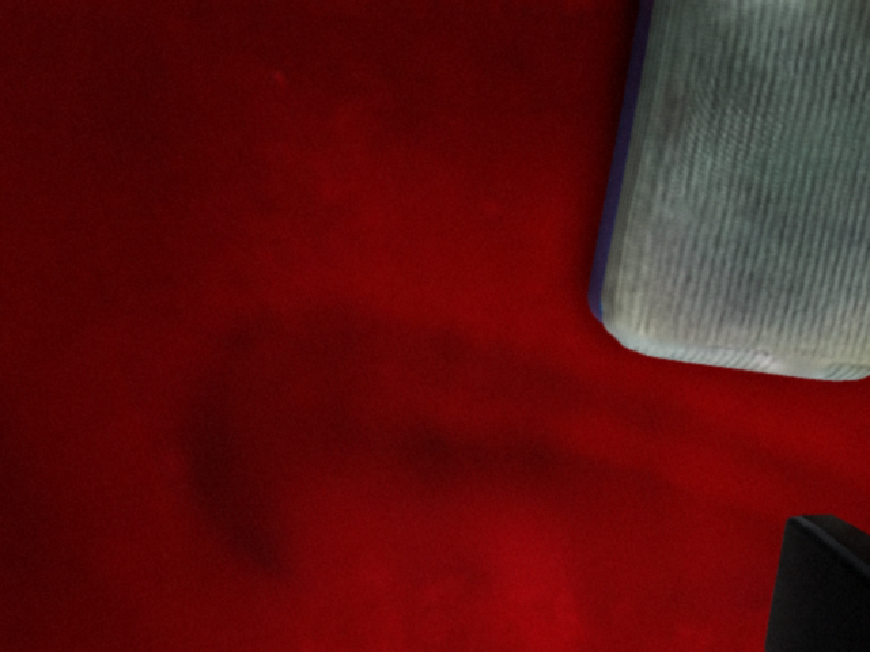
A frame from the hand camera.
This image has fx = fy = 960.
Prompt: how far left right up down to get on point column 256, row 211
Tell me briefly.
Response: That's 2.6 centimetres to the left and 2.4 centimetres up.

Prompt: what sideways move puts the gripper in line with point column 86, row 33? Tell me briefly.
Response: It's 5.7 centimetres to the left.

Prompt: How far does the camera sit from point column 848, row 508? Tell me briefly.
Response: Point column 848, row 508 sits about 21.3 centimetres away.

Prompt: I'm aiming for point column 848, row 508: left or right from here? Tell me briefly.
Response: Right, I think.

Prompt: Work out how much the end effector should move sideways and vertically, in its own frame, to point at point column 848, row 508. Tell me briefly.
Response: You'd move 10.1 centimetres to the right and 4.2 centimetres down.

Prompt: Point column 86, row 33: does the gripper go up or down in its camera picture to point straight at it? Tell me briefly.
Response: That's a move up.

